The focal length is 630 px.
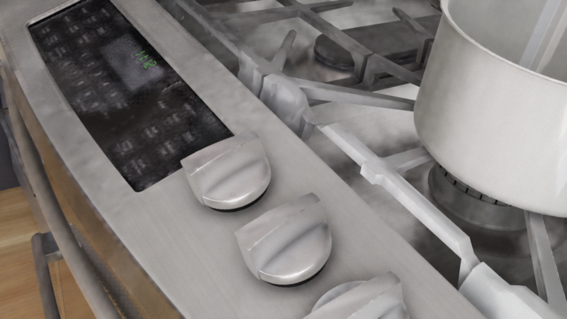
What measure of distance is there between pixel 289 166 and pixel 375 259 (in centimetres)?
9.5

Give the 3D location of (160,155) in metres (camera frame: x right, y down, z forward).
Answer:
(-0.091, -0.003, 0.463)

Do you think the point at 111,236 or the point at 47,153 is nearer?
the point at 111,236

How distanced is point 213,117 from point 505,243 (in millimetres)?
239

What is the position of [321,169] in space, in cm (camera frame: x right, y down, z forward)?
(2.6, 0.6, 41.7)

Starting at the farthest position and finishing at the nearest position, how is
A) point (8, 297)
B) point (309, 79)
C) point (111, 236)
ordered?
point (8, 297)
point (309, 79)
point (111, 236)

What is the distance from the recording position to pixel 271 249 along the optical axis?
0.35 m

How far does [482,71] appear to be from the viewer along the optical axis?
0.36 meters

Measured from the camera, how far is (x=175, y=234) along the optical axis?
1.324ft

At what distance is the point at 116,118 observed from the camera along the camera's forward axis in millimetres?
504

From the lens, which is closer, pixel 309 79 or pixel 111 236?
pixel 111 236

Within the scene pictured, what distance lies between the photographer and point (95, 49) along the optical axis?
0.58 m

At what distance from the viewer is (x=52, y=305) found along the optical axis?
89.3cm

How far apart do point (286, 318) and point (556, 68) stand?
0.30 meters

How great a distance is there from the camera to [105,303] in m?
0.52

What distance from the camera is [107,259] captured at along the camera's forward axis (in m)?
0.44

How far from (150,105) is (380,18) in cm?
40.4

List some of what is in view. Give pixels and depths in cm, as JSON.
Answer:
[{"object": "range knob", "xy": [290, 258], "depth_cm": 35.1}]
